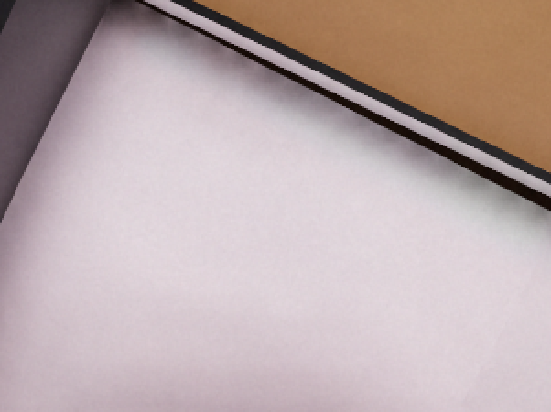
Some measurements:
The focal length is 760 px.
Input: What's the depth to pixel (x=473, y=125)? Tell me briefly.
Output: Pixel (x=473, y=125) is at a depth of 10.0 centimeters.
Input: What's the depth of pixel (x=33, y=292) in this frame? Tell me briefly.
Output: The distance from the camera to pixel (x=33, y=292) is 14.4 centimeters.
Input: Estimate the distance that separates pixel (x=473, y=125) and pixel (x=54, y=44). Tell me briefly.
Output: In the real scene, pixel (x=473, y=125) and pixel (x=54, y=44) are separated by 6.8 centimeters, point to point.
